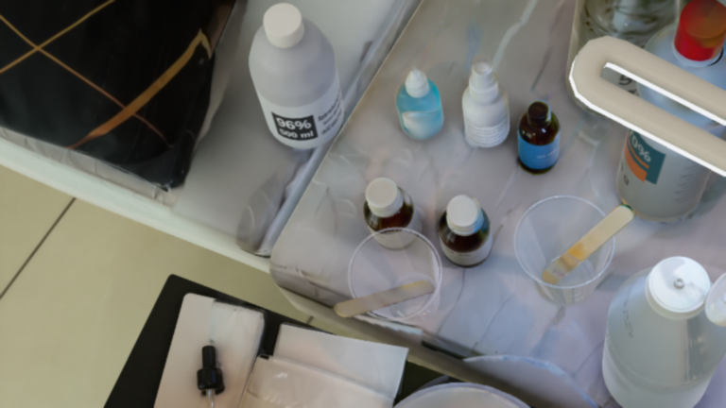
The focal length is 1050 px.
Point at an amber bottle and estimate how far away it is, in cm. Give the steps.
Position in the image: (546, 144)
Edges: (518, 140), (559, 140)
Apparent span = 559 - 518 = 41 px
True span ≈ 3.4 cm
Distance from the camera = focal length * true span / apparent span = 1050 * 3.4 / 41 = 87.1 cm
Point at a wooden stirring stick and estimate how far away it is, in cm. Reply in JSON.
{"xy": [424, 287], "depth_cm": 85.4}
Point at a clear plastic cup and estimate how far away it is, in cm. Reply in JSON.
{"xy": [404, 257], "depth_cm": 84.2}
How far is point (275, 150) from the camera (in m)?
0.953
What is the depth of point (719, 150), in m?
0.522
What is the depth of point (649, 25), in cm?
79.2
